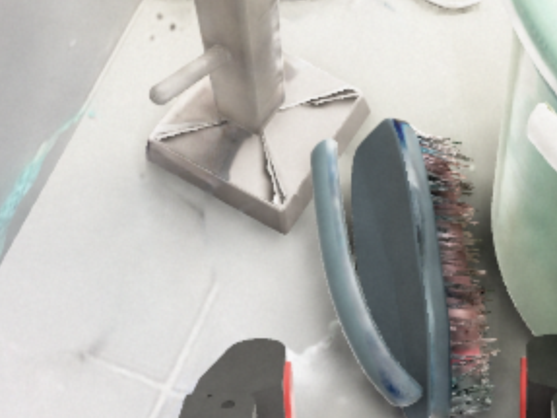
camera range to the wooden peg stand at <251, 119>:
59.4cm
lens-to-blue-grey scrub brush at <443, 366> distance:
52.4cm
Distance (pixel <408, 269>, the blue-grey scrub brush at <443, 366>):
5.3cm
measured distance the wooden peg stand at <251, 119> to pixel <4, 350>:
17.9cm
